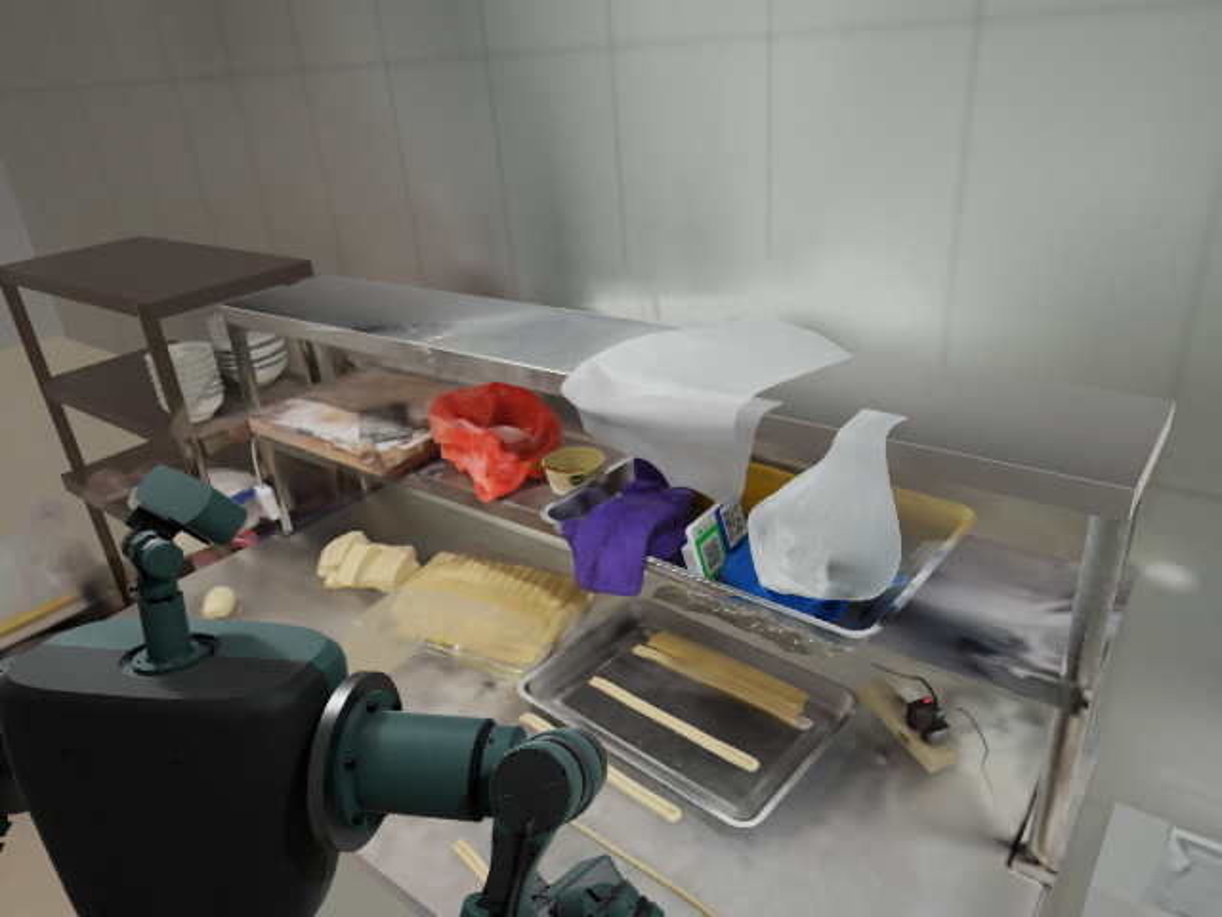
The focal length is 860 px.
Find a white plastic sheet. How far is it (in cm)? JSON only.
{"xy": [703, 394], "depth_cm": 115.2}
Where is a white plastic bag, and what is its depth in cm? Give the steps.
Location: (793, 543)
Edge pixels: (762, 501), (895, 506)
Size in pixels = sqrt((895 - 762)^2 + (506 - 501)^2) = 133 px
True size ≈ 16.6 cm
Depth = focal length * true size / size in pixels = 860 * 16.6 / 133 = 107.3 cm
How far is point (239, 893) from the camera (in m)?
0.808
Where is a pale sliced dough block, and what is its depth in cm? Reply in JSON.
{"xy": [505, 597], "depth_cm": 170.4}
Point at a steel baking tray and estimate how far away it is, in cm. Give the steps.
Location: (621, 631)
Edge pixels: (584, 633), (807, 769)
Size in pixels = sqrt((807 - 584)^2 + (769 - 633)^2) = 261 px
True size ≈ 47.6 cm
Depth = focal length * true size / size in pixels = 860 * 47.6 / 261 = 156.8 cm
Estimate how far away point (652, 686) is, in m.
1.527
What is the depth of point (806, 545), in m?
1.073
